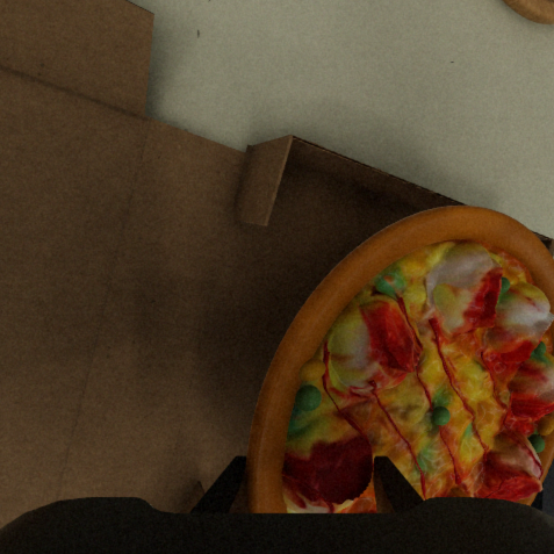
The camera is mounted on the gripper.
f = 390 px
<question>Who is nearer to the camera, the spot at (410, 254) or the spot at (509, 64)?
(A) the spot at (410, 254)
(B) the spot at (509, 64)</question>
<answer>(A) the spot at (410, 254)</answer>
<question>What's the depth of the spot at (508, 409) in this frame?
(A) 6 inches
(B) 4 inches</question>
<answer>(A) 6 inches</answer>
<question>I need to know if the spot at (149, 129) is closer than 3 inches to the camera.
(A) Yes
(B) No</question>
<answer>(B) No</answer>
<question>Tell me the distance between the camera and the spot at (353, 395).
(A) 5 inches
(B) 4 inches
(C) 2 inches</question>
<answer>(A) 5 inches</answer>
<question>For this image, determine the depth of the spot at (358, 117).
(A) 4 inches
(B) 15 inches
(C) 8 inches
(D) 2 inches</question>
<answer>(C) 8 inches</answer>
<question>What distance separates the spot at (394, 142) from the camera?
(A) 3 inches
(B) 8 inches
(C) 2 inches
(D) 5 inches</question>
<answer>(B) 8 inches</answer>
